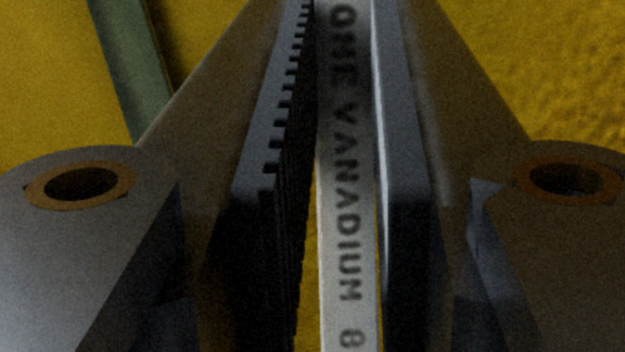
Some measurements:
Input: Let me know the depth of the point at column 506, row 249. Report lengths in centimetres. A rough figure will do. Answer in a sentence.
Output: The point at column 506, row 249 is at a depth of 3 centimetres.
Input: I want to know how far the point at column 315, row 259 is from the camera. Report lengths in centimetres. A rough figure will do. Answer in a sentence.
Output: The camera is separated from the point at column 315, row 259 by 17 centimetres.
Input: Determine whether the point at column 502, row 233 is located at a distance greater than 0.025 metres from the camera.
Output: Yes
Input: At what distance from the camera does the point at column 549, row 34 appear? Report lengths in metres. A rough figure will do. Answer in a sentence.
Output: The range from the camera to the point at column 549, row 34 is 0.16 metres.
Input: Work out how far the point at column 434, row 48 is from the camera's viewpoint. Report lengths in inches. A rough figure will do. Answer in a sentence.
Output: The distance between the lens and the point at column 434, row 48 is 3 inches.
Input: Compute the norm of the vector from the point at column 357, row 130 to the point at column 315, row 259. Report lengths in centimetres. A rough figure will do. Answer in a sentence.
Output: The real-world distance between the point at column 357, row 130 and the point at column 315, row 259 is approximately 7 centimetres.
